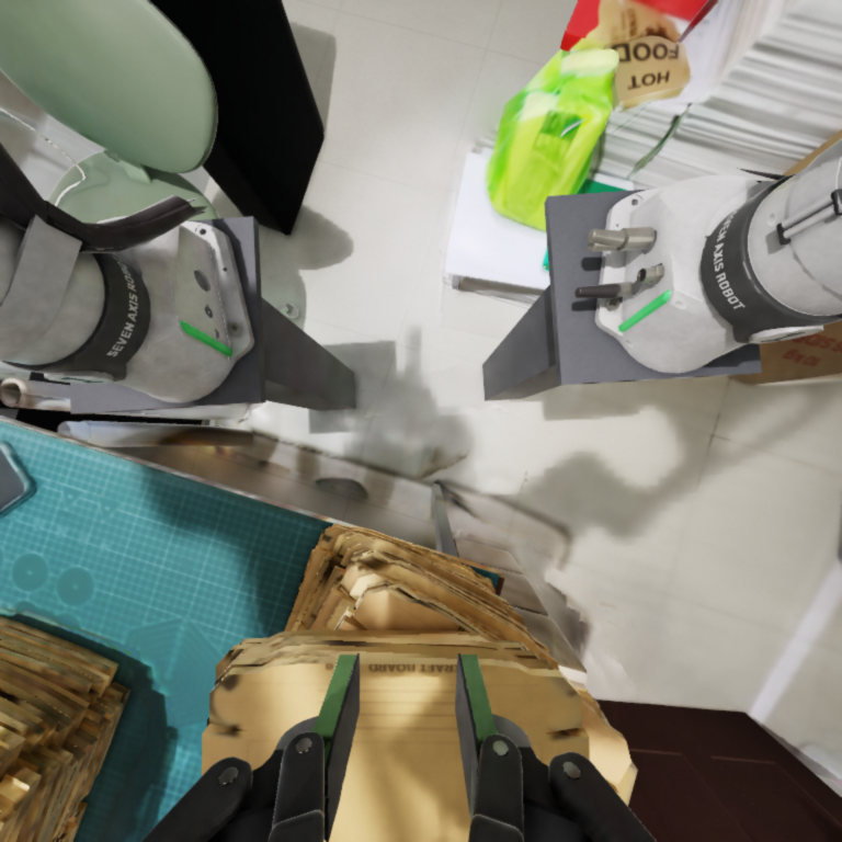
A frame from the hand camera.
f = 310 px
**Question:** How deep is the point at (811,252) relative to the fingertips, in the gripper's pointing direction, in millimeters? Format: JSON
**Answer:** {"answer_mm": 47}

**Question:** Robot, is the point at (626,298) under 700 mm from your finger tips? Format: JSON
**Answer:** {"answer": true}

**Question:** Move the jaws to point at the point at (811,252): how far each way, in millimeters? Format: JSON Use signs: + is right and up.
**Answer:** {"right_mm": 260, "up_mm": 228}

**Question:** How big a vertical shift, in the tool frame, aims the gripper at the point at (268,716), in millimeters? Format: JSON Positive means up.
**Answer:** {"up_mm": -55}

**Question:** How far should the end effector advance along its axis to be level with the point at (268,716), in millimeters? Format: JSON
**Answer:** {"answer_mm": 46}

